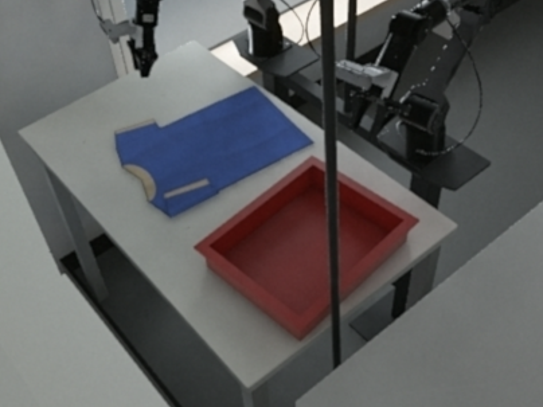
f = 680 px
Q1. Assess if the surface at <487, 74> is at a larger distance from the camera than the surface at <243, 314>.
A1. Yes

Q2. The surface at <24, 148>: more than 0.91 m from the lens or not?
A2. Yes

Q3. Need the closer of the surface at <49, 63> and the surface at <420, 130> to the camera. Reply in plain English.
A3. It looks like the surface at <420, 130> is nearer.

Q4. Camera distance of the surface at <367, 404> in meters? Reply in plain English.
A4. Roughly 1.2 m.

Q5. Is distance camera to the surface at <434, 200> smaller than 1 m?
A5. No

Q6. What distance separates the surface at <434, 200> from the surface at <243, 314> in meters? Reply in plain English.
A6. It's about 0.7 m.

